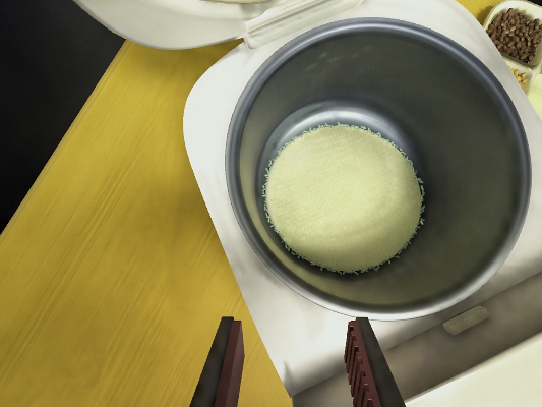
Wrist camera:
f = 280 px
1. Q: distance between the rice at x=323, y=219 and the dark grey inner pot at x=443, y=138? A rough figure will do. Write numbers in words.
thirteen centimetres
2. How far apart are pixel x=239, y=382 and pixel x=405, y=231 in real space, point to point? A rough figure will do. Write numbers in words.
twenty-four centimetres
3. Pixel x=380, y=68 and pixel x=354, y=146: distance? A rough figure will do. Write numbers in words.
eight centimetres
